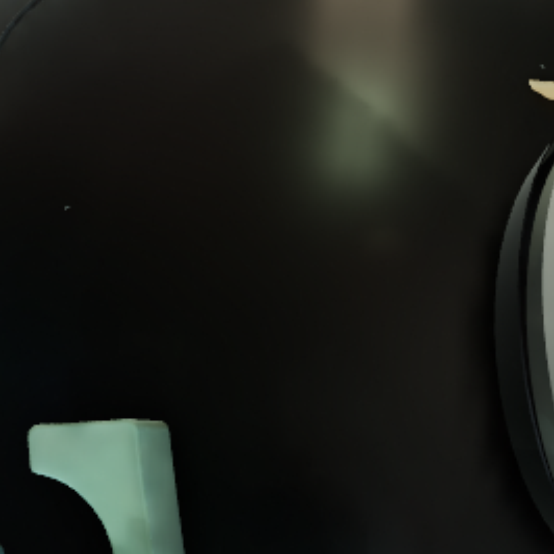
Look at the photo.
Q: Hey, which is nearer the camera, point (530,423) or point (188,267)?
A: Point (530,423), it seems.
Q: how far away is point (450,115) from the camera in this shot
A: It's roughly 5.9 inches from the lens.
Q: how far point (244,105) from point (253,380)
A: It comes to 3.6 inches.
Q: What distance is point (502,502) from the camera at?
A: 4.4 inches, roughly.
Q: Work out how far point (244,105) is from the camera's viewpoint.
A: Around 6.1 inches.
